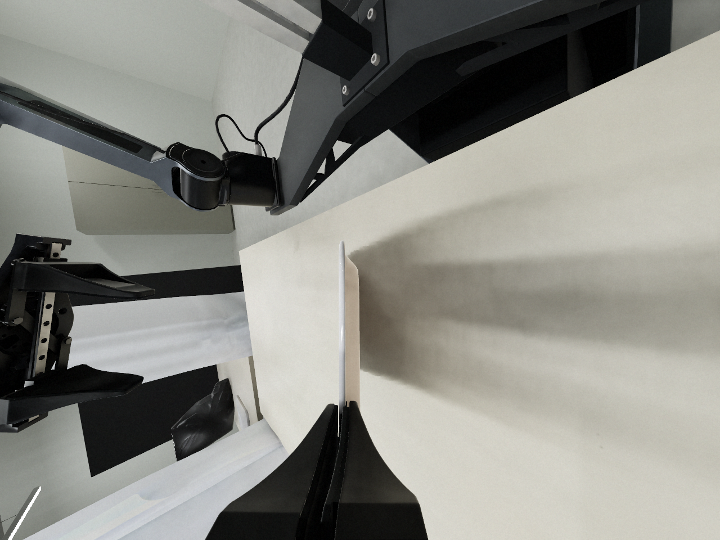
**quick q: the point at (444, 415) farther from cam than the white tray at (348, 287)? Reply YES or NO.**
YES

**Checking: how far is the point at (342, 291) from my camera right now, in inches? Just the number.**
4.3

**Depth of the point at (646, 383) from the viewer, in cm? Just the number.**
14.0

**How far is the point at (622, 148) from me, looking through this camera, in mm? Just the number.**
136

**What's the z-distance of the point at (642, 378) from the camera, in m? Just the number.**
0.141

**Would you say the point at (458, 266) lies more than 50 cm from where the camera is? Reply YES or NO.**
NO

